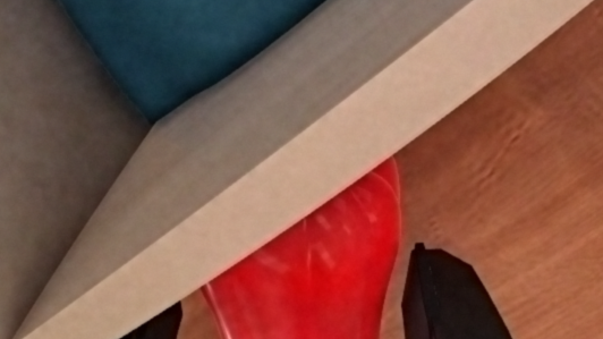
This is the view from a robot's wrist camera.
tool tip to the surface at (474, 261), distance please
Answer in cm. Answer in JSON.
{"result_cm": 5.3}
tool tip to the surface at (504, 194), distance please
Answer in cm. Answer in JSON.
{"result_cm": 5.7}
